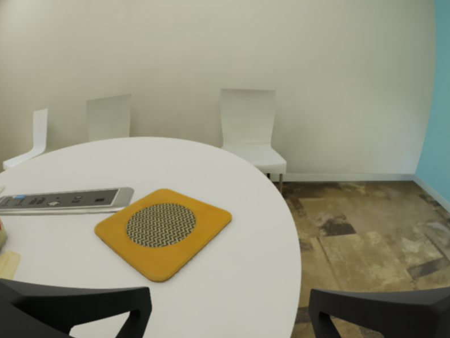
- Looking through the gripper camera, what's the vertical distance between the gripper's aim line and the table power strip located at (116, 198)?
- 0.034 m up
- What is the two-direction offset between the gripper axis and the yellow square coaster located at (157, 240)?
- 0.093 m left / 0.010 m down
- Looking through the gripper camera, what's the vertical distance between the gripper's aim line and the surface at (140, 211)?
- 0.017 m up
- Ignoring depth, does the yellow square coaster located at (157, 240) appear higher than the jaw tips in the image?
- yes
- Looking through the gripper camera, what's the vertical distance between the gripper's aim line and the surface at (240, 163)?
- 0.104 m up
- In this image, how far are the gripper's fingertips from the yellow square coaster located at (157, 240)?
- 0.179 m
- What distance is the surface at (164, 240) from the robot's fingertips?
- 0.176 m
